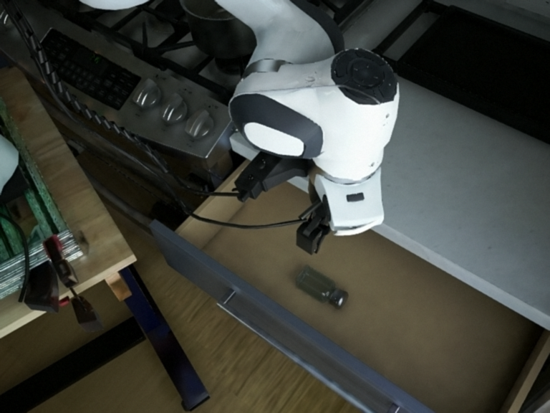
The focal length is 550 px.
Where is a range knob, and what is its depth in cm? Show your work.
Position in the image: (198, 124)
Endpoints: (190, 135), (209, 116)
Size in the image = sqrt((209 - 190)**2 + (135 - 116)**2) = 27 px
Actual size ~ 5.1 cm
Distance from the camera = focal length * actual size / size in the image = 550 * 5.1 / 27 = 103.9 cm
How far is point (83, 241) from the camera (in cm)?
97.1
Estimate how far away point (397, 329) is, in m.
0.99
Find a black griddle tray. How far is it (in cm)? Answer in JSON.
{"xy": [505, 92], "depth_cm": 102.1}
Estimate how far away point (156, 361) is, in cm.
174.2
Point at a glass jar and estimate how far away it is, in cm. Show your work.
Position in the image: (324, 290)
Endpoints: (299, 273), (332, 294)
Size in the image = sqrt((332 - 299)**2 + (294 - 273)**2) = 39 px
Actual size ~ 7.2 cm
Distance from the camera = focal length * actual size / size in the image = 550 * 7.2 / 39 = 101.5 cm
